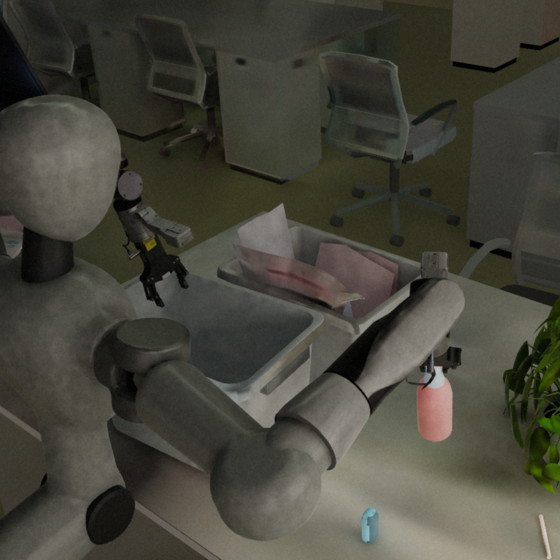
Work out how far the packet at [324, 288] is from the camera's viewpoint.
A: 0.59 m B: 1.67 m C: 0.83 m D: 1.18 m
B
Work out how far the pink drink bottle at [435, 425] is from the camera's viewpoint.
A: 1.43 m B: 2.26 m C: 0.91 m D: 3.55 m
A
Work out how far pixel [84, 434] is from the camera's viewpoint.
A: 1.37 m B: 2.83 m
A
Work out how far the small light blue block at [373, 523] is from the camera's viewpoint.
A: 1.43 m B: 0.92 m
A
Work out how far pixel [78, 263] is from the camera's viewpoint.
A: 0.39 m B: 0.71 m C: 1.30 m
C
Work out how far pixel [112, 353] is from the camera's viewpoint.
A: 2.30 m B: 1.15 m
B
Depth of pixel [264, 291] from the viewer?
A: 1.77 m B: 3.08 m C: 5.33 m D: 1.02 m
A
